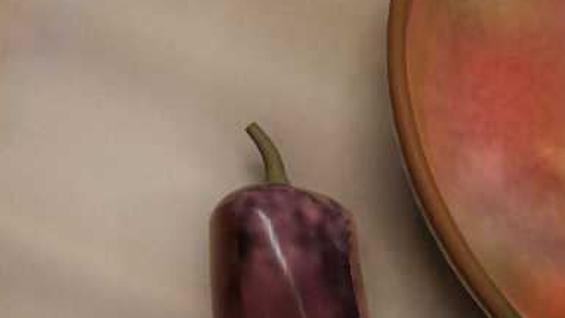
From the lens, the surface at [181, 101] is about 7.4 inches away.
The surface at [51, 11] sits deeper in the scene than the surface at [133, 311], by 1.2 inches.
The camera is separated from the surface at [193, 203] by 7.0 inches.
